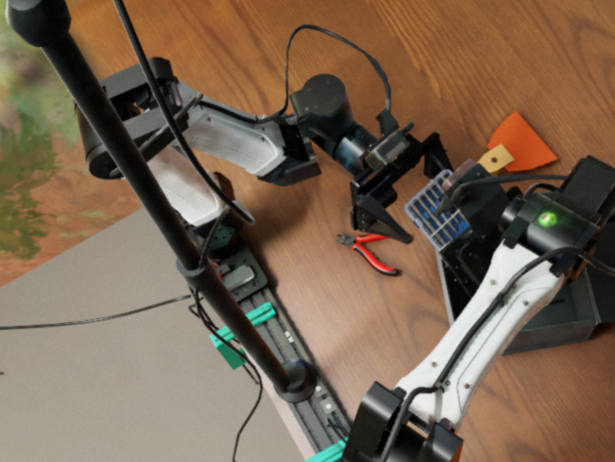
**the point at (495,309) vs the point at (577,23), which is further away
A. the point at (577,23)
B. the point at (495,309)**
A.

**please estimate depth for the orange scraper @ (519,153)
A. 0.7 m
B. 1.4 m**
B.

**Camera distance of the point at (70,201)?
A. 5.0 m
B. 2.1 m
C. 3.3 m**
B.

